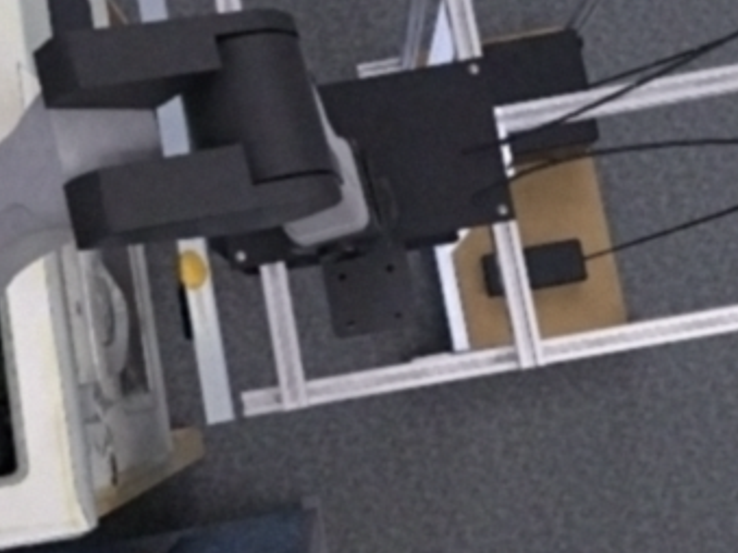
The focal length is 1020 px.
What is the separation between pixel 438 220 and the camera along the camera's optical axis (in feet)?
2.741

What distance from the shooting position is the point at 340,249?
2.348 feet

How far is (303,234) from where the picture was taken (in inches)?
26.55

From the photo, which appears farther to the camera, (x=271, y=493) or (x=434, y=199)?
(x=271, y=493)

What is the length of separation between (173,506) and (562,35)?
0.880 metres

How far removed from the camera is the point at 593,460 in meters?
1.530

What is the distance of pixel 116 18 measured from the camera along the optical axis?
56.24 inches

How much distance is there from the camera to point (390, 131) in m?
0.842

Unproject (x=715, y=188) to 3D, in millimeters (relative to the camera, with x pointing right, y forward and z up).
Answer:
(525, 1565, 135)

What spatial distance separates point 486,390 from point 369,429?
0.185m

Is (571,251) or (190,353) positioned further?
(190,353)

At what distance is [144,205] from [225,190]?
0.035 metres

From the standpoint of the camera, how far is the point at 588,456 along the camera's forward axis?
1.530m

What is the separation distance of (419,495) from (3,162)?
45.33 inches

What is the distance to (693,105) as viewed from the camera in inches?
62.04

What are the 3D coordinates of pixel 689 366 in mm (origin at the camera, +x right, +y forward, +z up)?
(474, 1542, -133)

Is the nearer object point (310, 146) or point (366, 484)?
point (310, 146)

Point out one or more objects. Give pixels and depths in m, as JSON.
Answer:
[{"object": "oven door", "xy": [136, 425], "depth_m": 1.094}]
